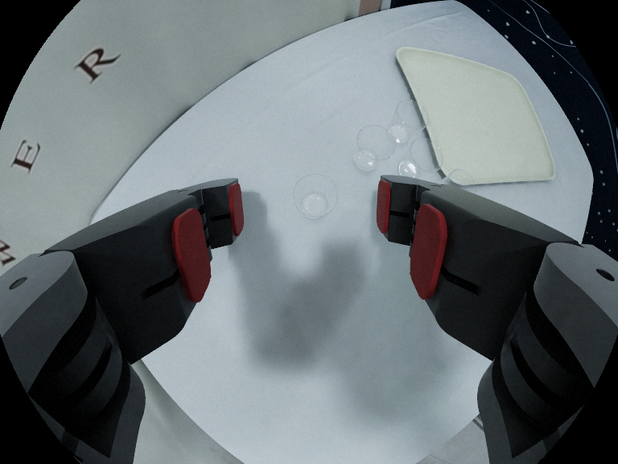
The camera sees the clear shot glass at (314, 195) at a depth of 20 cm.
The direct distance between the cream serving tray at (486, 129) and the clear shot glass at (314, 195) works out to 26 cm.
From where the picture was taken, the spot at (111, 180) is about 21 cm away.
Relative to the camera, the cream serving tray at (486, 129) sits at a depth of 21 cm.
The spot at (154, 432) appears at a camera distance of 15 cm.
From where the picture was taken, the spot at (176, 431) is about 17 cm away.
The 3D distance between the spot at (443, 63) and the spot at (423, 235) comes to 32 cm.
